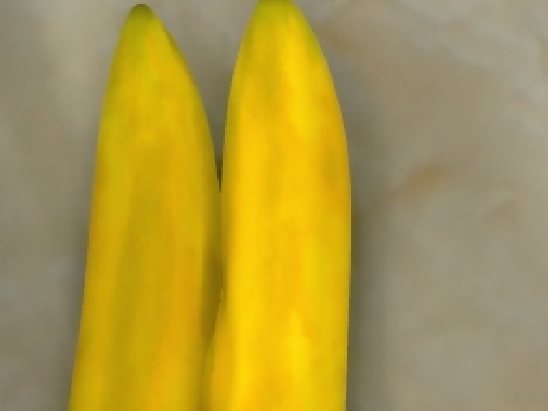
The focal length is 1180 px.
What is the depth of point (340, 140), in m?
0.33
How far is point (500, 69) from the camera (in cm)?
36.9
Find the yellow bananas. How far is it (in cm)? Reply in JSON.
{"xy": [177, 300], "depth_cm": 30.0}
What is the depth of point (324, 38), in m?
0.36
